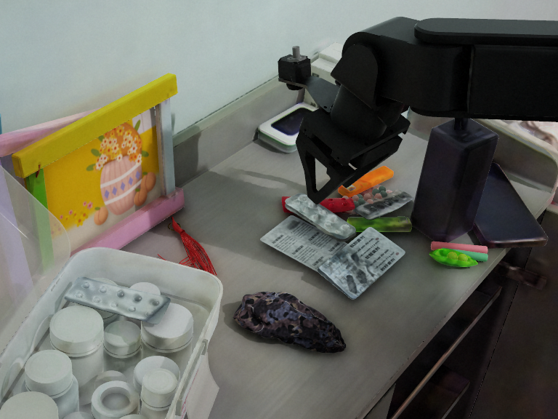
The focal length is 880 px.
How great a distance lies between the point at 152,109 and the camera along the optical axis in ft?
2.989

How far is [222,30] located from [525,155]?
15.61 inches

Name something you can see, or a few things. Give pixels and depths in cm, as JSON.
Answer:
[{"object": "white blister pack", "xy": [338, 229], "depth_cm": 95.0}, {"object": "silver blister pack", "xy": [301, 239], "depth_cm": 94.4}, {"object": "dark purple block", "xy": [445, 169], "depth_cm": 92.7}, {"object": "narrow silver tablet strip", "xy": [139, 300], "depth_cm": 73.3}]

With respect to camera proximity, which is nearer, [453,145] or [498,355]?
[453,145]

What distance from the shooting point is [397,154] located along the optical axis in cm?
111.6

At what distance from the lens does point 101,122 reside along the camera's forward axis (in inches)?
32.63

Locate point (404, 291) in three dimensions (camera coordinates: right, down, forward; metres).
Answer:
(0.128, 0.084, 0.909)

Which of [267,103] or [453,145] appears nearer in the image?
[453,145]

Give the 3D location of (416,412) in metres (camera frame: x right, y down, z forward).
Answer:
(0.192, 0.283, 1.238)

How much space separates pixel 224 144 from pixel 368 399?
0.389 meters

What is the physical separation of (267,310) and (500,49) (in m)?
0.313

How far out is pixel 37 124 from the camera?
0.827 m

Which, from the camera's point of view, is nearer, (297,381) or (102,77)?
(297,381)

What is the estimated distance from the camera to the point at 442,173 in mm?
933

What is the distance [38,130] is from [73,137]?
1.30 inches

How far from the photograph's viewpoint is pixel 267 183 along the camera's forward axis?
103.4 centimetres

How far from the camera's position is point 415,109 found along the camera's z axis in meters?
0.795

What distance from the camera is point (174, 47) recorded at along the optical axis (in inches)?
37.51
